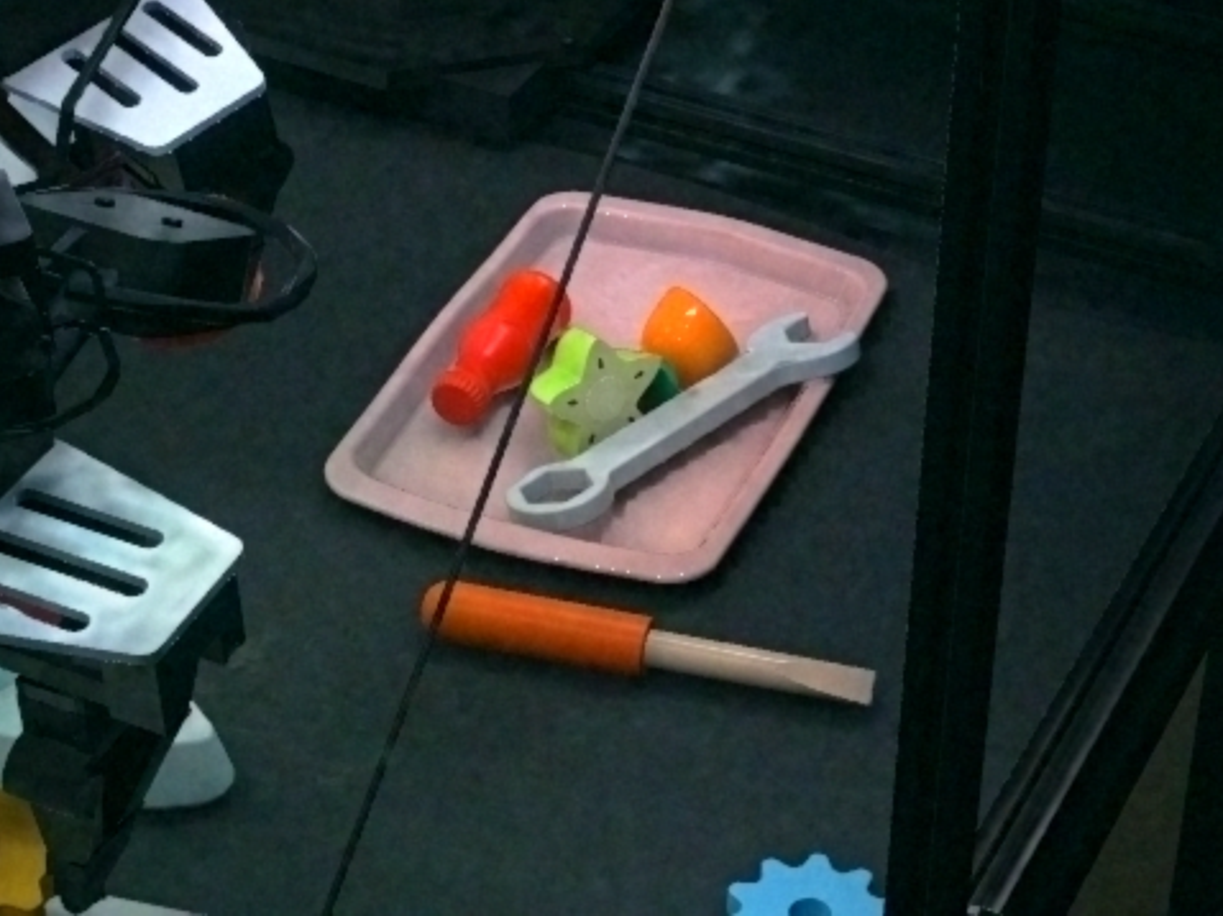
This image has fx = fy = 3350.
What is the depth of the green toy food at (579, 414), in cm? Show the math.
Physical span ≈ 4.5 cm
Endpoints: (565, 455), (606, 343)
Span in pixels = sqrt((606 - 565)^2 + (455 - 343)^2) = 119 px
Distance = focal length * physical span / span in pixels = 3350 * 4.5 / 119 = 126.7 cm
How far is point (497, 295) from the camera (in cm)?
130.0
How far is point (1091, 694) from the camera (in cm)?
111.4
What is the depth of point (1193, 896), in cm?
166.2
